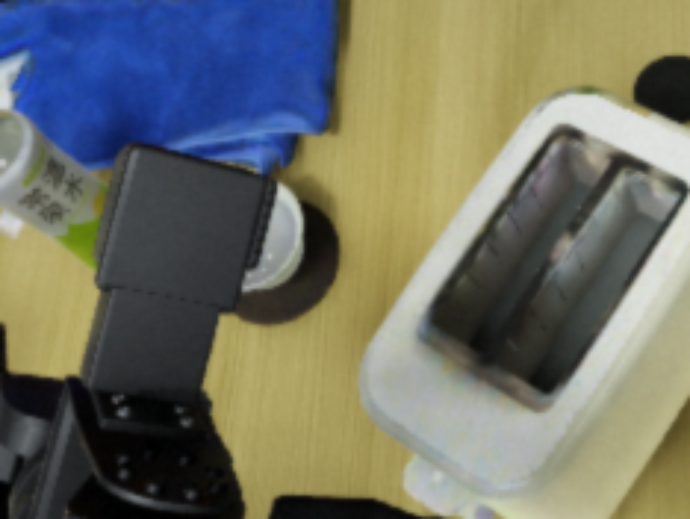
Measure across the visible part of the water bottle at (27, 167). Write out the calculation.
Physical size ≈ 5.6 cm
Edges: (2, 209), (46, 136)
Apparent size = √((46 − 2)² + (209 − 136)²) = 85 px
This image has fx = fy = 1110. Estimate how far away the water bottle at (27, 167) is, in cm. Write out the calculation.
Depth = focal length × physical size / apparent size = 1110 × 5.6 / 85 = 73.1 cm
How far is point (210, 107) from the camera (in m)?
0.865
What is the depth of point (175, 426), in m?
0.314
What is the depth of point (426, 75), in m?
0.861
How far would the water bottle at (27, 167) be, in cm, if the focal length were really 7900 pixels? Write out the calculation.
Depth = focal length × physical size / apparent size = 7900 × 5.6 / 85 = 520.5 cm
